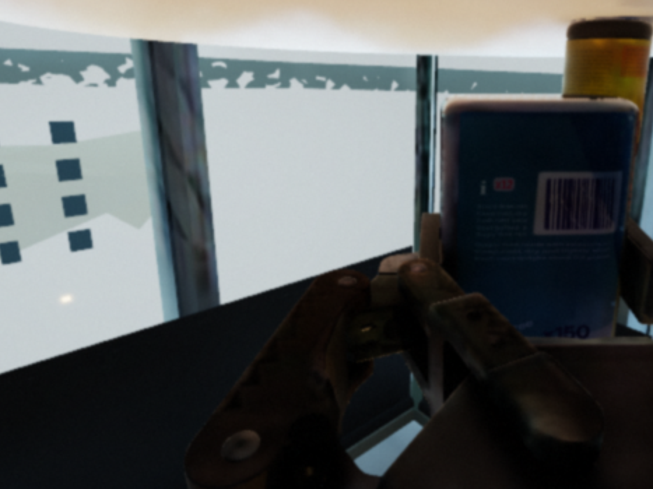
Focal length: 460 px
(1) Give me the depth of the point at 471,250.
Solution: 12.9 cm
(2) Of the point at 227,450 and the point at 590,213, which sits deeper in the scene?
Solution: the point at 590,213
(3) Looking at this photo, what's the depth of the point at 449,137?
Solution: 12.0 cm
(4) Depth of the point at 169,120 from the viewer?
Solution: 137.9 cm
(5) What's the distance from my viewpoint to the point at 639,382?
Solution: 7.7 cm
(6) Estimate how far from the lens the point at 176,178 is.
Solution: 142.8 cm
(7) How far does the point at 449,137 sit from the point at 227,450?
Solution: 8.7 cm
(8) Report the point-to-point distance between the point at 471,250 and the point at 639,382.
Solution: 5.9 cm
